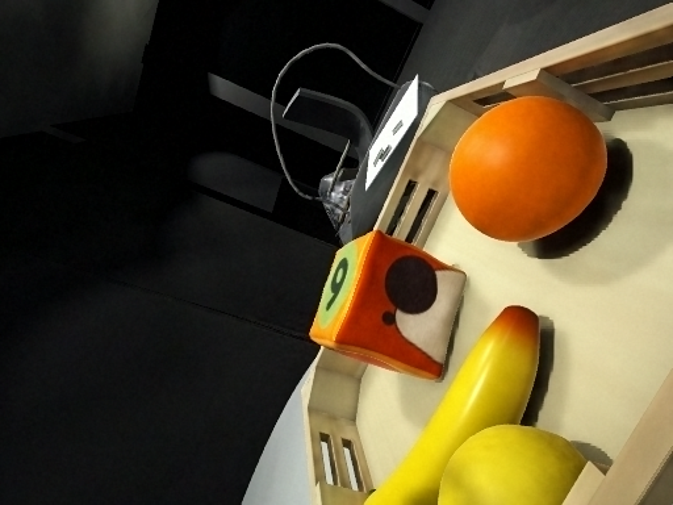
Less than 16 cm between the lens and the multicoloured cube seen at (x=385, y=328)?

Nope.

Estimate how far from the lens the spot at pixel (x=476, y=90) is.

25.2 cm.

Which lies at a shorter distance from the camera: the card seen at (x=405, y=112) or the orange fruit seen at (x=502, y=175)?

The orange fruit.

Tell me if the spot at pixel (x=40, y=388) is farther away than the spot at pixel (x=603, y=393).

Yep.

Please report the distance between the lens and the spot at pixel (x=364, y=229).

114.4 cm.

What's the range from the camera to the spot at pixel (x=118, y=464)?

107.7 cm.

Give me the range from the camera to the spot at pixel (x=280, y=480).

52.6 cm.

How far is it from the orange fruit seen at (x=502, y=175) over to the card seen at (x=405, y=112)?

104.0 cm.

